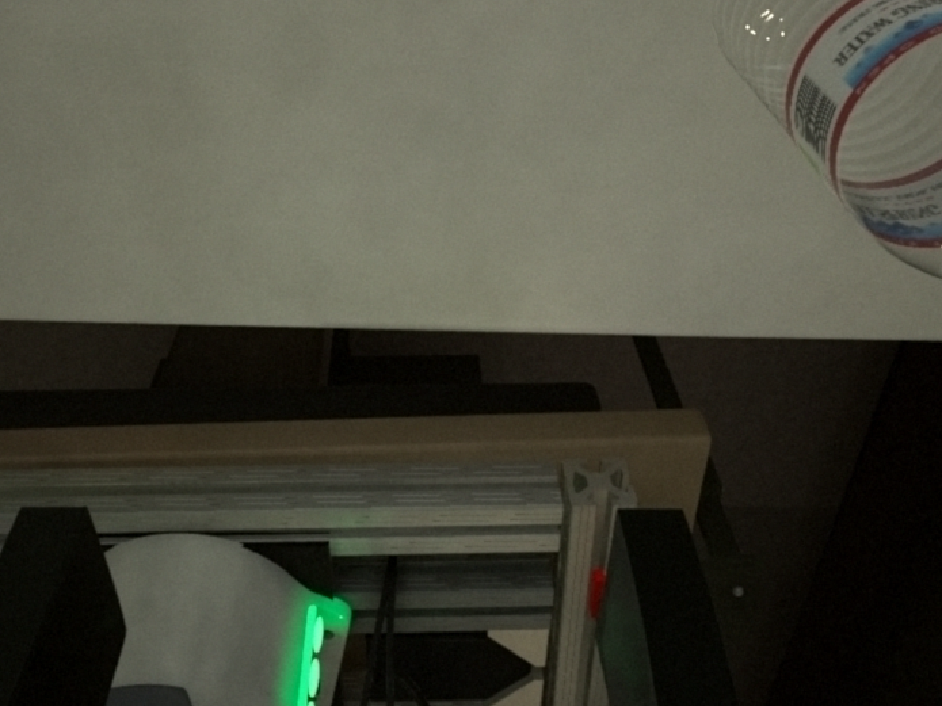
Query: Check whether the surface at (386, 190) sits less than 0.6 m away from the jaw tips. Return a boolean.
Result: True
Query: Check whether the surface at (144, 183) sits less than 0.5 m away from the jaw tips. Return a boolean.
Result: True
